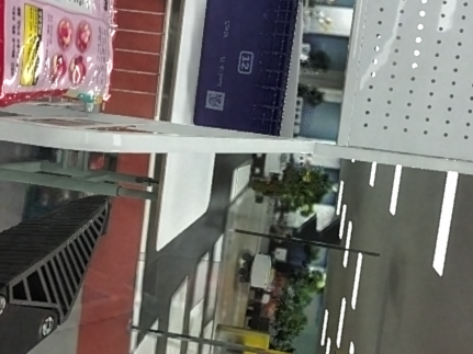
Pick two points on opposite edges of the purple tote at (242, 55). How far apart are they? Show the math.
True size ≈ 36.3 cm
Edge pixels: (200, 51), (299, 62)
Size in the image = √((299 − 200)² + (62 − 51)²) = 100 px
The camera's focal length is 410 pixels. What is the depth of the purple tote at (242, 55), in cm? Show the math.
Depth = focal length × true size ÷ size in the image = 410 × 36.3 ÷ 100 = 148.8 cm
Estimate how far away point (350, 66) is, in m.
0.513
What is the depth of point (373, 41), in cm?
51.0
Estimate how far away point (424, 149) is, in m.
0.513
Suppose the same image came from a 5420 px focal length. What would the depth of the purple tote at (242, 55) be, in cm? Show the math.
Depth = focal length × true size ÷ size in the image = 5420 × 36.3 ÷ 100 = 1967.5 cm
